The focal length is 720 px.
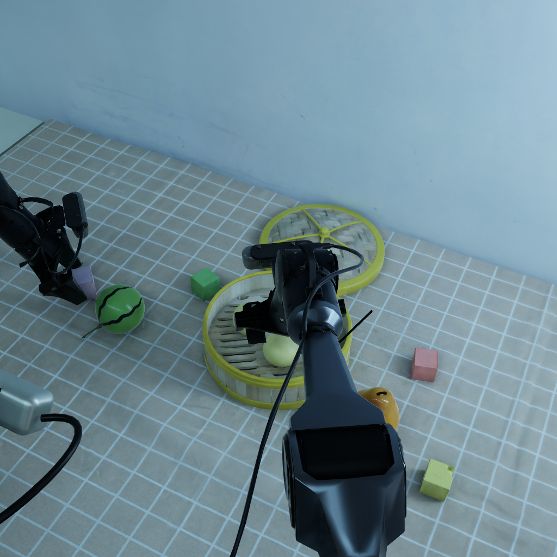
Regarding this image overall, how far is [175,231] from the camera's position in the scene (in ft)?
4.227

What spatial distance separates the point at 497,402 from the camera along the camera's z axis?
3.430ft

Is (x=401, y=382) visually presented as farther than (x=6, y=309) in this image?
No

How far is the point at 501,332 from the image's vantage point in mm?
1142

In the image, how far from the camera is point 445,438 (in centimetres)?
100.2

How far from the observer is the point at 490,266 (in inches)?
49.11

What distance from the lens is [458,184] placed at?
1.180 meters

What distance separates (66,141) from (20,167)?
113 millimetres

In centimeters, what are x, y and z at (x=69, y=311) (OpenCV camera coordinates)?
(-33.4, 5.3, 114.8)

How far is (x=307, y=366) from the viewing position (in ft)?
2.163

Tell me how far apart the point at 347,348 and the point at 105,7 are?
75.0cm

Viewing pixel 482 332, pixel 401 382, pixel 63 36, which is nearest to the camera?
pixel 401 382

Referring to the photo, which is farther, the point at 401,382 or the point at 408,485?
the point at 401,382

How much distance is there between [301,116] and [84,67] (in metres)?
0.464

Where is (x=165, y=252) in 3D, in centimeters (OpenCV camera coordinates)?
(-19.8, -4.6, 125.0)

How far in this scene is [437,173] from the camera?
1.185 m

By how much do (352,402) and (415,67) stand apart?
0.644 metres

